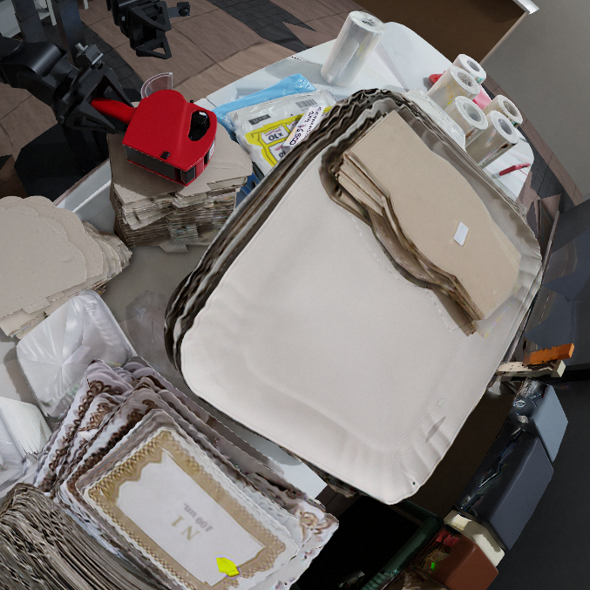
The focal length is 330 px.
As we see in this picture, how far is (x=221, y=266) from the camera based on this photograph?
27.4 cm

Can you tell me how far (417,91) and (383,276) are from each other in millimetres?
473

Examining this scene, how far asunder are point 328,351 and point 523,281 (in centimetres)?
24.5

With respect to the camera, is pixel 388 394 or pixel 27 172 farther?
pixel 27 172

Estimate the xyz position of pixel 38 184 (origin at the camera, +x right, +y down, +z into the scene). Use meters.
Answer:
(-0.943, -0.401, 0.924)

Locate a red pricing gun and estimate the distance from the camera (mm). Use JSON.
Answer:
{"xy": [158, 139], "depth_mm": 411}

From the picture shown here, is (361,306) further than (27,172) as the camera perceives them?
No

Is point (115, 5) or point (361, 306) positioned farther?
point (115, 5)

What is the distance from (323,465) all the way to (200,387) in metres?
0.132

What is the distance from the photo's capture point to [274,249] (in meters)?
0.284

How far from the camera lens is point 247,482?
0.339 m

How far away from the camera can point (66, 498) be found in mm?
282

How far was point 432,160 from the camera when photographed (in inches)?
11.81

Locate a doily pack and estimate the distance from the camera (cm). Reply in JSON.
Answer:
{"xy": [191, 503], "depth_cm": 30.1}

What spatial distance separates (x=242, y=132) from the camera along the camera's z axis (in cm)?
52.2

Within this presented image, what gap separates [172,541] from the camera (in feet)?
0.932

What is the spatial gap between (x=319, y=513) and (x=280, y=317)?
0.889 feet

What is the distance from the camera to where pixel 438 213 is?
0.297 meters

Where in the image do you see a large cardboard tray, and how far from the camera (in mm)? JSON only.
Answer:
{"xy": [317, 388], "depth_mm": 288}

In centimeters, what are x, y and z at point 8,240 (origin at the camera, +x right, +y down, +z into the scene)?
(-49.3, -9.0, 41.8)
